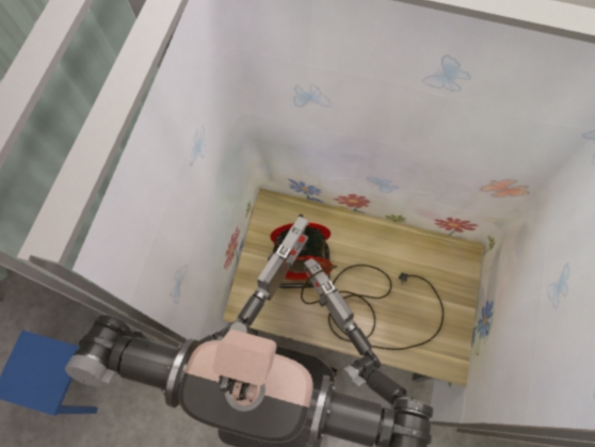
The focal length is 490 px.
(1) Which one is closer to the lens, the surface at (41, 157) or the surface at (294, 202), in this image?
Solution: The nearer to the camera, of the surface at (41, 157) and the surface at (294, 202), is the surface at (41, 157).
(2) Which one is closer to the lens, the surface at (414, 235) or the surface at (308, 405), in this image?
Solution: The nearer to the camera, of the surface at (414, 235) and the surface at (308, 405), is the surface at (308, 405).
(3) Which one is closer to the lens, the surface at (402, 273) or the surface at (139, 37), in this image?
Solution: The nearer to the camera, of the surface at (402, 273) and the surface at (139, 37), is the surface at (139, 37).
